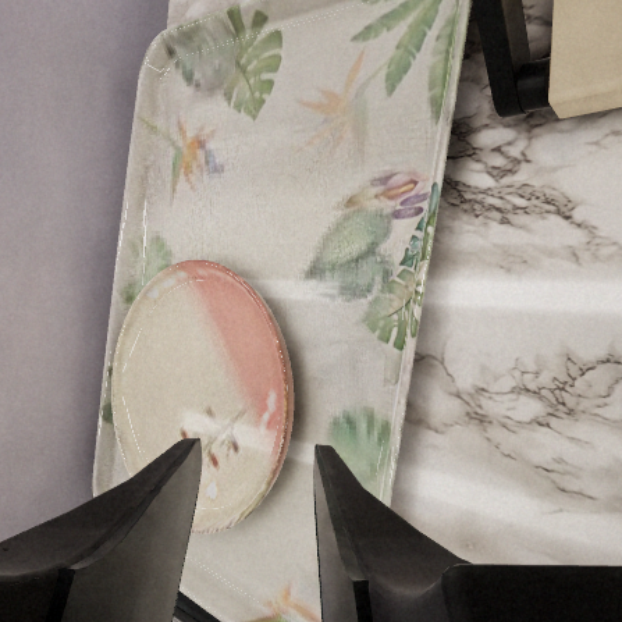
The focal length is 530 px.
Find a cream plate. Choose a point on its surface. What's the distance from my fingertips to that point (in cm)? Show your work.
Where the fingertips would meet: at (257, 436), depth ≈ 14.2 cm
Cream plate: at (206, 359), depth ≈ 41.4 cm
Ahead = object depth − fingertip depth = 41.4 − 14.2 = 27.2 cm
Right of the fingertips ≈ -6.1 cm
Down from the fingertips ≈ -0.7 cm
Straight-line distance = √(ahead² + right² + down²) = √(27.2² + (-6.1)² + (-0.7)²) = 27.9 cm
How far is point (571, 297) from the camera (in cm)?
26.3
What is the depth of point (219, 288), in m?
0.41
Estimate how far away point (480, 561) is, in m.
0.29
